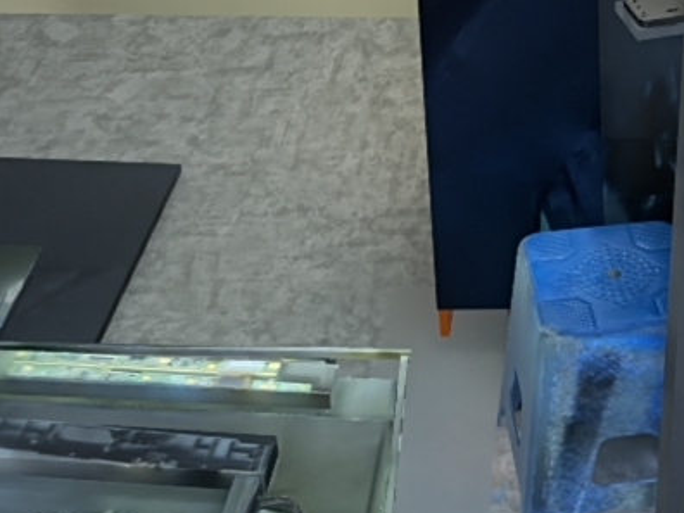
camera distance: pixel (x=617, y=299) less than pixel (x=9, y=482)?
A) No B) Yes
A) No
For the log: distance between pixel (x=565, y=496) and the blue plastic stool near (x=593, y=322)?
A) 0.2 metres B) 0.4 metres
B) 0.4 metres
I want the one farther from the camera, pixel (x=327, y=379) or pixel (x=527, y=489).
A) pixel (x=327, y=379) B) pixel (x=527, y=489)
B) pixel (x=527, y=489)
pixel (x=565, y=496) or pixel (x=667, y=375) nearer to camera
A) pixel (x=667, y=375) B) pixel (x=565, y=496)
A) pixel (x=667, y=375)
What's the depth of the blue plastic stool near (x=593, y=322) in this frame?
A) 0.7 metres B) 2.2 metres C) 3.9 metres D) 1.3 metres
B) 2.2 metres
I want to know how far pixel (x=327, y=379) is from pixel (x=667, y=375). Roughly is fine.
0.6 metres.
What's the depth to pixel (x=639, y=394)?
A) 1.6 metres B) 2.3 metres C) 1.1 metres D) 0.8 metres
B) 2.3 metres
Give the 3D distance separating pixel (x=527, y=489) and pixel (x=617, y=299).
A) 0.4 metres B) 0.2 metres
A) 0.4 metres
